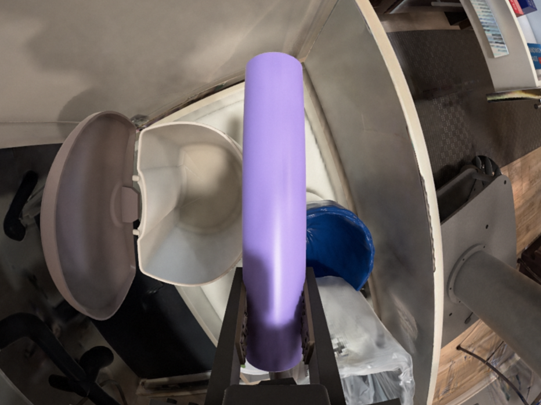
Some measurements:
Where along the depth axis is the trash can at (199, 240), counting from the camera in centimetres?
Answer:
55.8
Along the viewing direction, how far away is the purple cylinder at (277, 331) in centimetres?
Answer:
10.8
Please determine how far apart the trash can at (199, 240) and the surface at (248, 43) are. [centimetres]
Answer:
43.1
